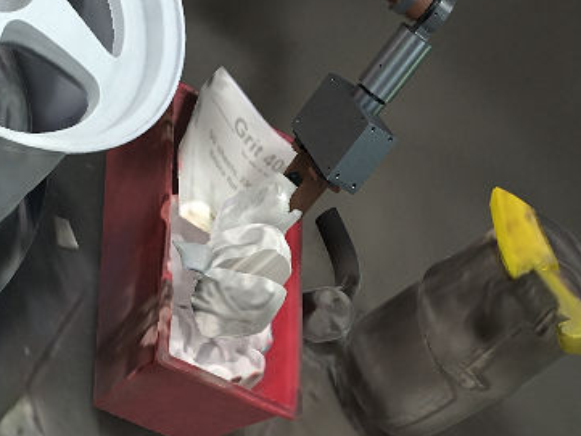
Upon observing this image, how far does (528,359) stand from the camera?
252.9 centimetres

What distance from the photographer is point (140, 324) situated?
233.7cm

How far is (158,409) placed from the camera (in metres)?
2.371

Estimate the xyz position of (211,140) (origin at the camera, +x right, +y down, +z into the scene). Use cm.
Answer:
(-9.8, -9.6, 250.7)

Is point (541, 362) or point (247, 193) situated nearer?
point (247, 193)

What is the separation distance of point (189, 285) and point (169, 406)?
0.567 feet

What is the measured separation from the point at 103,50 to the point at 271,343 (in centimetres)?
49.2

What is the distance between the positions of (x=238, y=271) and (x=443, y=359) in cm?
35.3

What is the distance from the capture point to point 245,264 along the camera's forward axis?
92.50 inches

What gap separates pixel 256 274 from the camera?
2365 mm

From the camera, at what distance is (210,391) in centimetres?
232.5

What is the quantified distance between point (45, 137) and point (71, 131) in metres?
0.040

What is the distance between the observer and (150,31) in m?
2.155

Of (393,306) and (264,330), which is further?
(393,306)

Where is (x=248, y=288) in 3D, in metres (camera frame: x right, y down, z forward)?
(-0.048, 0.081, 2.311)

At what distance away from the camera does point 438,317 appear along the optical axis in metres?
2.579

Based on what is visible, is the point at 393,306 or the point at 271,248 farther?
the point at 393,306
